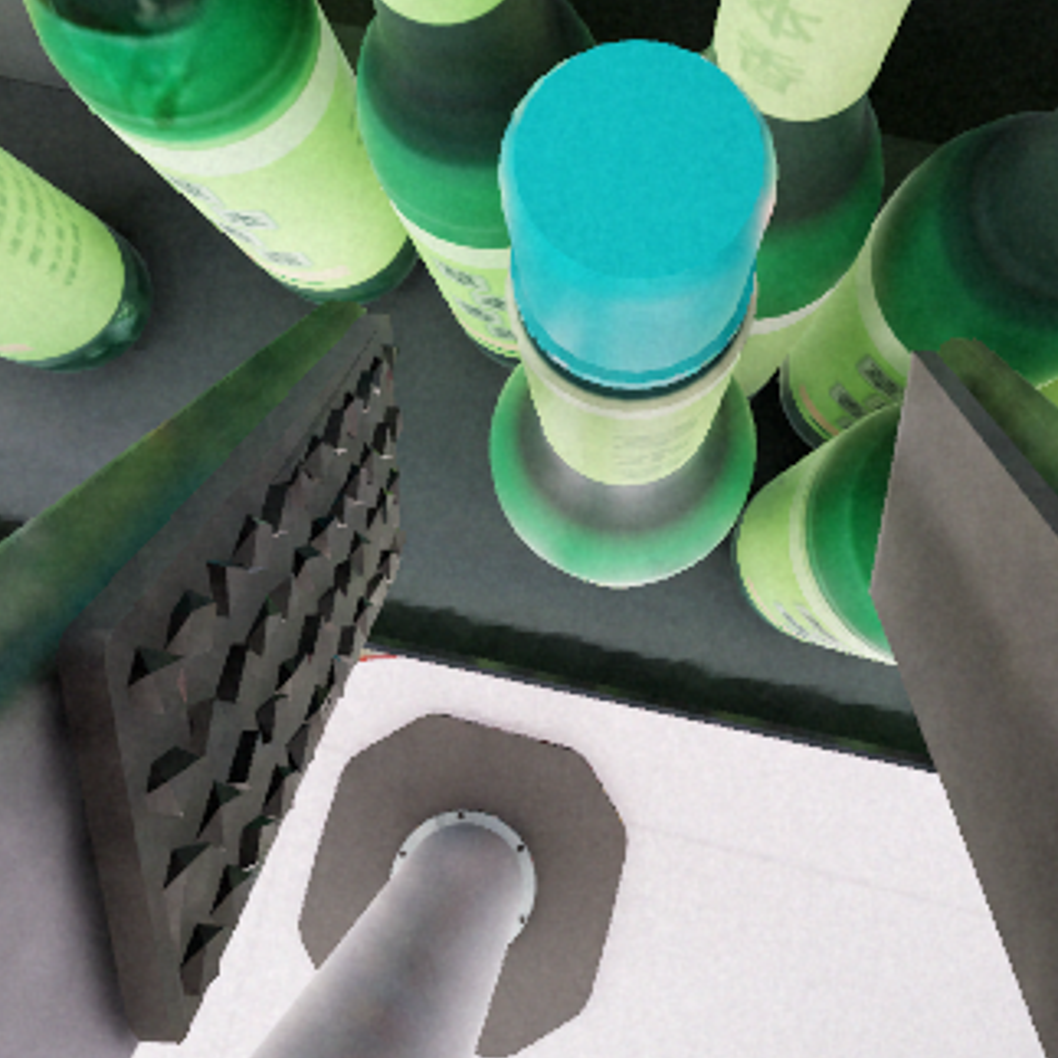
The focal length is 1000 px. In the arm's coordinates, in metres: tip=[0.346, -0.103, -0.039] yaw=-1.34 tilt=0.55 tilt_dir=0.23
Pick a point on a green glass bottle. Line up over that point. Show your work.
Green glass bottle: at (257, 126)
Where the gripper would land: (632, 510)
Offset right in the image ≈ -0.076 m
Offset up in the image ≈ 0.073 m
Image right, in the arm's axes = (cos(yaw), sin(yaw)) = (cos(-1.34), sin(-1.34)) = (0.229, -0.973)
Image up, in the arm's axes = (-sin(yaw), cos(yaw)) = (0.973, 0.229)
Move = offset right × image right + offset up × image up = -0.076 × (0.229, -0.973) + 0.073 × (0.973, 0.229) = (0.054, 0.091) m
New position = tip + move = (0.346, -0.103) + (0.054, 0.091) = (0.400, -0.012) m
Distance to move = √(0.054² + 0.091²) = 0.106 m
Lined up before the move (within 0.02 m)? 0.106 ≥ 0.02, so no
